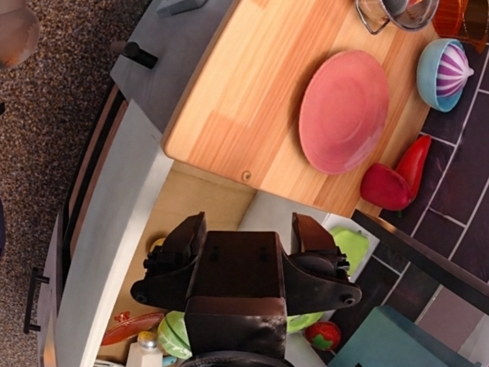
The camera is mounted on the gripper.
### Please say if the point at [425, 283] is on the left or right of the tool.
Right.

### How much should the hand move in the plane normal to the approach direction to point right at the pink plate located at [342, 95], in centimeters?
Right by 6.9 centimeters, up by 7.1 centimeters.

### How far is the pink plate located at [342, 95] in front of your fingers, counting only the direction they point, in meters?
0.068 meters.

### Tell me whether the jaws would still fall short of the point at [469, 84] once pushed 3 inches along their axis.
Yes.

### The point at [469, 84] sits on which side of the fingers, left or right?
Right.

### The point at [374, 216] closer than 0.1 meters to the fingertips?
No.

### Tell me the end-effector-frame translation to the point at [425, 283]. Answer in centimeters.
Right by 18.1 centimeters, down by 11.8 centimeters, forward by 6.4 centimeters.

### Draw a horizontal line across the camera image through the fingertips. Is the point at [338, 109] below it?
No.

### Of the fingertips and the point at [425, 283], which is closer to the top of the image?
The fingertips.

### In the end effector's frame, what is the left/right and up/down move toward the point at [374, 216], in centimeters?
Right by 12.8 centimeters, down by 6.1 centimeters.

